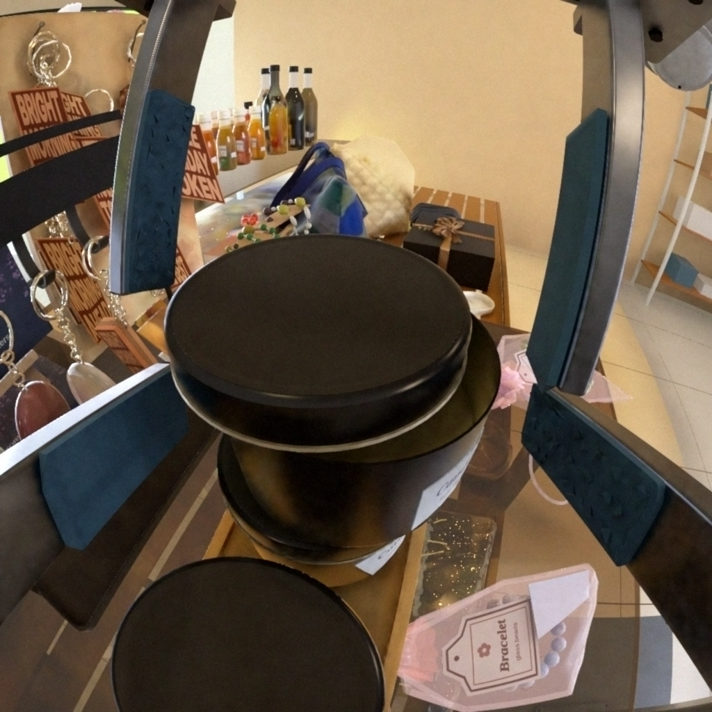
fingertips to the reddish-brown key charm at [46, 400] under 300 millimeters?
yes

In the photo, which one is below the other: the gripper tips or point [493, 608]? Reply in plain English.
In the photo, point [493, 608] is below the gripper tips.

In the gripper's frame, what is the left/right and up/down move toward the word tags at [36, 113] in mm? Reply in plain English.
Just 188 millimeters left and 144 millimeters up.

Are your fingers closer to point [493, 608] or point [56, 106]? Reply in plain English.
Looks like point [493, 608].

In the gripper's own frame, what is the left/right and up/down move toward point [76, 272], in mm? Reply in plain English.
Move the gripper 207 millimeters left and 44 millimeters up.

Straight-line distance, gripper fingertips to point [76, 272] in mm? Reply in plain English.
247 millimeters, roughly.

